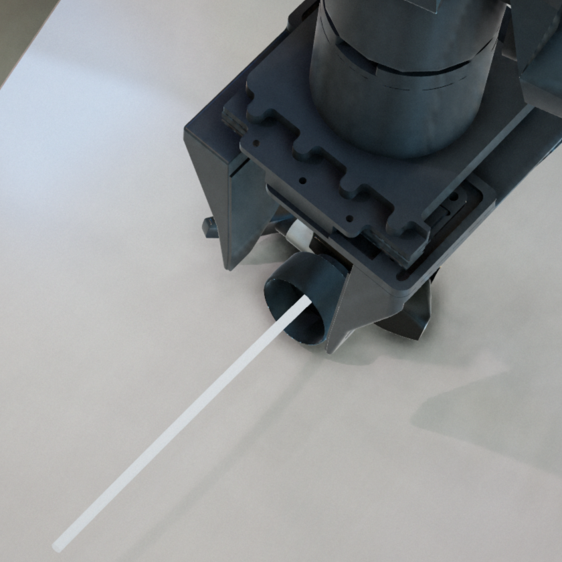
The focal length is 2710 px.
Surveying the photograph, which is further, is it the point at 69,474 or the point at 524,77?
the point at 69,474

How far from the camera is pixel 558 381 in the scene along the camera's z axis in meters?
1.001

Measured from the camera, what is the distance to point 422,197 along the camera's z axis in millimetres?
868

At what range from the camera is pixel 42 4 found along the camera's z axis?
6.260ft

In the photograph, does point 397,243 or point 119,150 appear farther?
point 119,150

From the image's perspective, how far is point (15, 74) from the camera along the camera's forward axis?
1049 millimetres

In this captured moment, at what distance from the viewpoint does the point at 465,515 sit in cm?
97.9

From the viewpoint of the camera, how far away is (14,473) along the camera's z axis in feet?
3.221

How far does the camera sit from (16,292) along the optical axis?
3.317ft

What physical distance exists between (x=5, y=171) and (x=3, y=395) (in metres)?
0.092

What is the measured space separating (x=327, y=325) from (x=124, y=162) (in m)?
0.112

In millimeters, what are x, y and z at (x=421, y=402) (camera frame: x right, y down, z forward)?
(52, 45, 997)

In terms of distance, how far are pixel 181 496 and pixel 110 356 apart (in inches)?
2.39

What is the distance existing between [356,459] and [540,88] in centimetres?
23.5

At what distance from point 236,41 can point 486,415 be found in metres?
0.181

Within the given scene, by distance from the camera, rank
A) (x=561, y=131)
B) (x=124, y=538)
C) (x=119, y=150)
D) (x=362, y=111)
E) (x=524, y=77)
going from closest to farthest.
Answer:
1. (x=524, y=77)
2. (x=362, y=111)
3. (x=561, y=131)
4. (x=124, y=538)
5. (x=119, y=150)

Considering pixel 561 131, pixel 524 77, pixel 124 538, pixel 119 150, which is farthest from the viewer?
pixel 119 150

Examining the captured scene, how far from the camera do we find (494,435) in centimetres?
99.2

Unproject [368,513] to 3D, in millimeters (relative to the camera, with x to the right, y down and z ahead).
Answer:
(32, 84, 978)

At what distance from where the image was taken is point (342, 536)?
0.975 metres

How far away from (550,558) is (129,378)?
167 mm

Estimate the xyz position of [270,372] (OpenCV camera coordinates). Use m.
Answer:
(-0.004, 0.034, 1.000)

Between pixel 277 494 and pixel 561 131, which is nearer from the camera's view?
pixel 561 131
